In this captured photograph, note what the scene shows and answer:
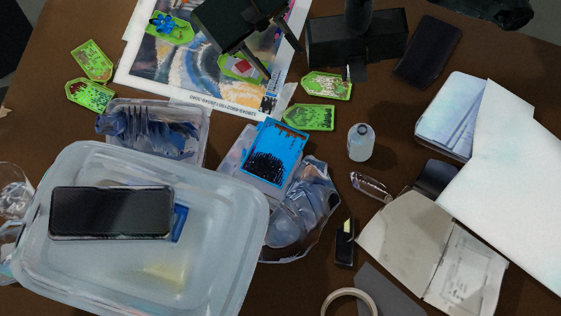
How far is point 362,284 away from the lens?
1.421 meters

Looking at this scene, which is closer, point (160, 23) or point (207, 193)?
point (207, 193)

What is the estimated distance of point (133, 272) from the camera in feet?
4.091

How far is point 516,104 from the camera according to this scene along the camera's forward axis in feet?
4.905

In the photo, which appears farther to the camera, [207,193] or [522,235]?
[522,235]

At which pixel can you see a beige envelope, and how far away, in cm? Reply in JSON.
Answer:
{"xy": [409, 242], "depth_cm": 143.2}

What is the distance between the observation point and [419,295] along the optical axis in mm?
1401

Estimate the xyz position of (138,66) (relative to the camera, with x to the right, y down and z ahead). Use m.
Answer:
(-0.263, -0.170, 1.578)

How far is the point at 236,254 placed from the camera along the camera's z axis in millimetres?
1239

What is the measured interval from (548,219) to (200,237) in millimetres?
565

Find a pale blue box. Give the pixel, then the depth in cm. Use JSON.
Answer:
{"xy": [435, 121], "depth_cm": 149.8}

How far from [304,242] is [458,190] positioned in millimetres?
270

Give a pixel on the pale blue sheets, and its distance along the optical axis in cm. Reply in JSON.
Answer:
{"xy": [455, 140], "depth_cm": 148.2}

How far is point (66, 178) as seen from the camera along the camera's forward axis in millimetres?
1294

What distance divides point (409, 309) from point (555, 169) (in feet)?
1.108

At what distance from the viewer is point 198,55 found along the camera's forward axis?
158.1 centimetres

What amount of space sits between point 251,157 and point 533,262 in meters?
0.498

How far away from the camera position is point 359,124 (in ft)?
4.628

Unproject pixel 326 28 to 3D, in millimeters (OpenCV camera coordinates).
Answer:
(69, -193, 1275)

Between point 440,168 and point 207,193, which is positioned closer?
point 207,193
